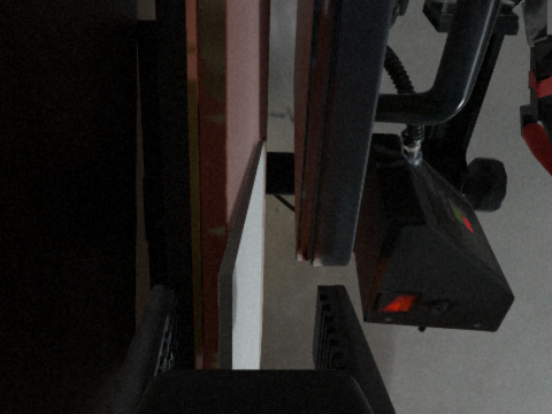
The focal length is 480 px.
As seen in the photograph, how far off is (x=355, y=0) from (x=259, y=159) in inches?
4.15

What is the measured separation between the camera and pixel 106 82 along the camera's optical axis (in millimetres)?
311

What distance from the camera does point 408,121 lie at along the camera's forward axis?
12.83 inches

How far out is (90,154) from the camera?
29.0 centimetres

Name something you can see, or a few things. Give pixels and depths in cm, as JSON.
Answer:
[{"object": "white square sheet", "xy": [230, 277], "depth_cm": 11.5}]

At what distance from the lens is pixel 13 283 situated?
8.10 inches

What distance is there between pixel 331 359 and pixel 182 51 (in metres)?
0.09

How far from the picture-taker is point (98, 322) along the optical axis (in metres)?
0.31

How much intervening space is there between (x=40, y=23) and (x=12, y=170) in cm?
7.6

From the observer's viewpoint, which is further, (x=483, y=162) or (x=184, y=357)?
(x=483, y=162)

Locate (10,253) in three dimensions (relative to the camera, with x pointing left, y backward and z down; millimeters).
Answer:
(117, -204, 21)

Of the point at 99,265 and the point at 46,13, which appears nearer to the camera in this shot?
the point at 46,13

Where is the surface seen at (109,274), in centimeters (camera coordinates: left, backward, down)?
(11.9, -33.2, 4.8)

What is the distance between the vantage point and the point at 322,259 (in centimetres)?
38.3

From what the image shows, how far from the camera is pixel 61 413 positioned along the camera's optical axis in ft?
0.86

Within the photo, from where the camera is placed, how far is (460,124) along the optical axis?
52.3cm

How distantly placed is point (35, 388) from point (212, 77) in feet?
0.63

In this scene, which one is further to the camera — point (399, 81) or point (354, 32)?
point (399, 81)
